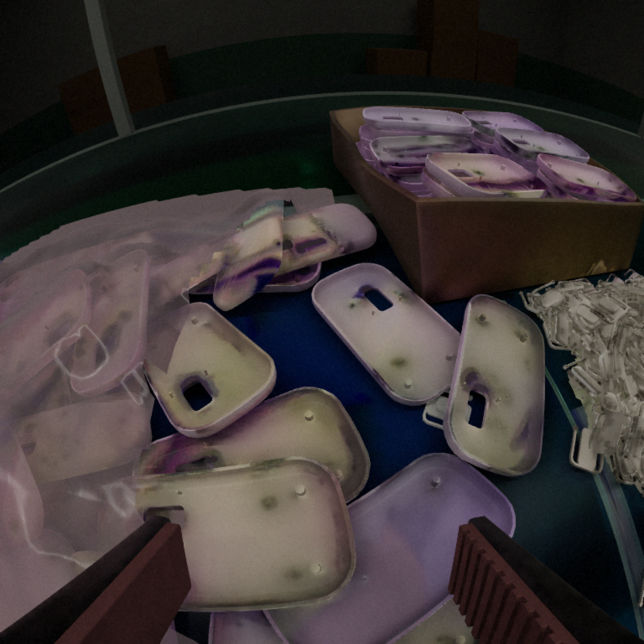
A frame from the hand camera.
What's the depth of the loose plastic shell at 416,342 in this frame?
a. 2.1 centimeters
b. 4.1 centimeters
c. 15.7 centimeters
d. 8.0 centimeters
c.
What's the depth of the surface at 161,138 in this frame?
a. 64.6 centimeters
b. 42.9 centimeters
b.
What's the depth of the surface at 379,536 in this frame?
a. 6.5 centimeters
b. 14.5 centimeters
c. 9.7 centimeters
c.
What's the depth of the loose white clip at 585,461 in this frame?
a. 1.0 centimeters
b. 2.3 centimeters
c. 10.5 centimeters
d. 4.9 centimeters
c.
